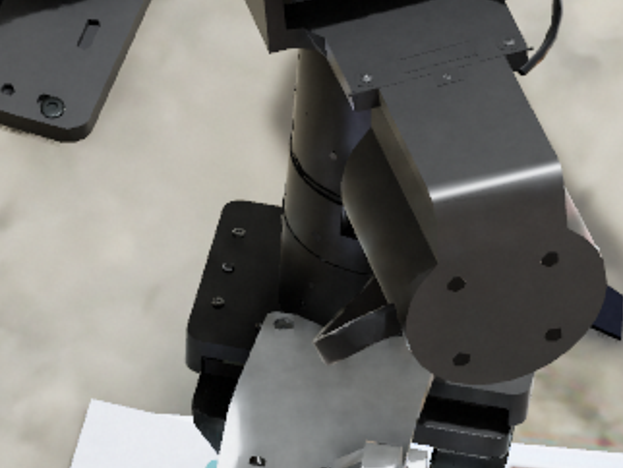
Depth-wise, which is further back, point column 190, row 467 or point column 428, row 389? Point column 190, row 467 is deeper.
Give the depth of point column 343, row 300 relative to the camera. Close to 119.4 centimeters.
Tell me whether point column 182, row 405 is closer to the camera than point column 554, row 24. Nope
depth of point column 331, row 352 Approximately 112.2 centimeters.
i need the depth for point column 374, row 333 Close to 110.9 centimeters.
